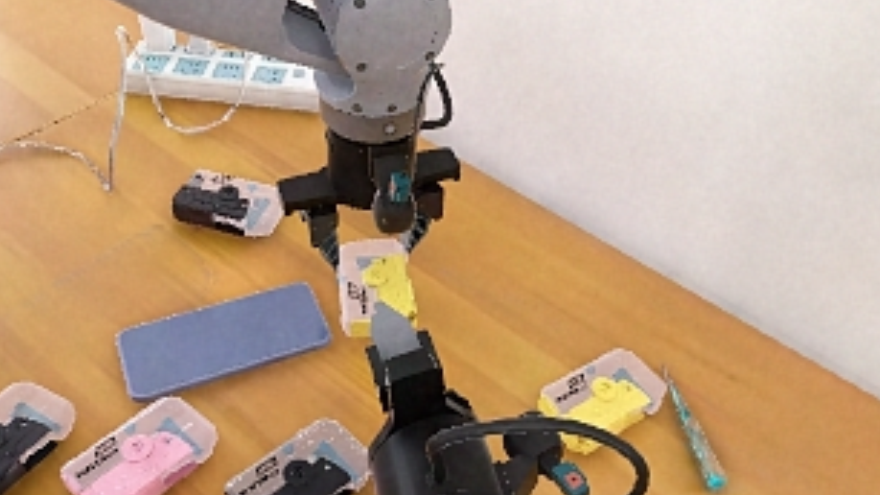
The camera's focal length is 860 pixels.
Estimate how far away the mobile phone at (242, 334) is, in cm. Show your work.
Real span ≈ 15.8 cm
Edges: (124, 369), (321, 312)
Span in pixels = √((321 − 124)² + (369 − 312)²) = 205 px
Distance from the camera = focal length × real span ÷ span in pixels = 860 × 15.8 ÷ 205 = 66.3 cm
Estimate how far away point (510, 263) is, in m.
0.799
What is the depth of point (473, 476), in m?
0.440
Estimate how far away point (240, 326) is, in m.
0.704
